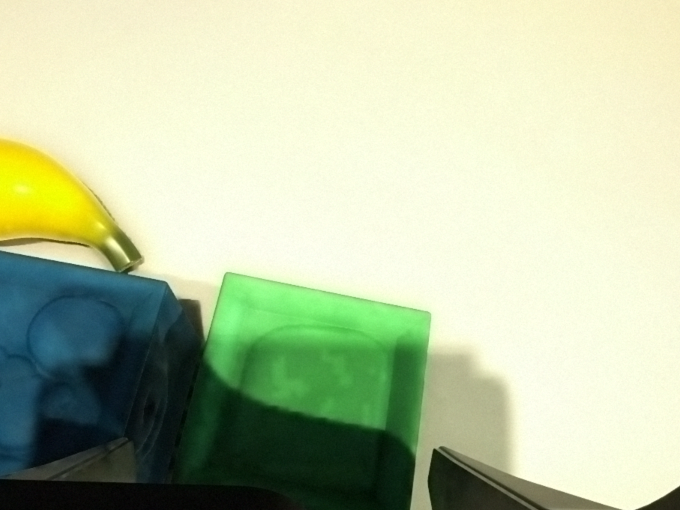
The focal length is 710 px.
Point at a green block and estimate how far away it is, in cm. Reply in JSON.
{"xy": [283, 416], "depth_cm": 16.9}
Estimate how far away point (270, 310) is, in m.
0.18
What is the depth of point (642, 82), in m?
0.28
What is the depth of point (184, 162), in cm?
25.7
